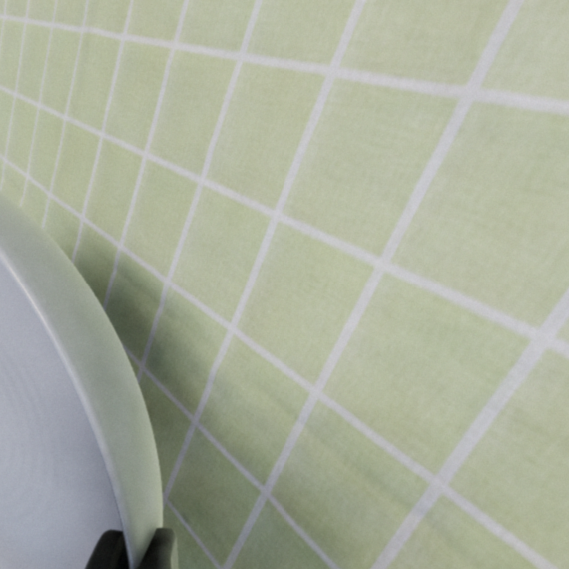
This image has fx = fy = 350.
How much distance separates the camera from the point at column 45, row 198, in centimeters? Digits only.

19.6

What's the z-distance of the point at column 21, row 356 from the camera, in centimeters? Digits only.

8.9

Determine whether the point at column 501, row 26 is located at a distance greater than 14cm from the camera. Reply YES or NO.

NO

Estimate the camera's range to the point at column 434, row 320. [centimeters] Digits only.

10.4

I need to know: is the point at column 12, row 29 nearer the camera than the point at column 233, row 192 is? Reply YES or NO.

NO

